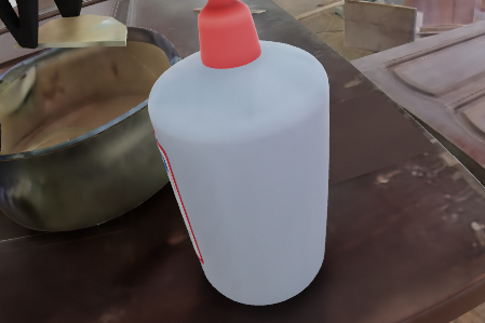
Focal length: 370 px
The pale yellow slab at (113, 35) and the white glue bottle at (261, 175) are 0.135 m apart.
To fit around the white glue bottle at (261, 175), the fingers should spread 0.047 m.
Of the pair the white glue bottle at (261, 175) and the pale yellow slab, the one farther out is the pale yellow slab.
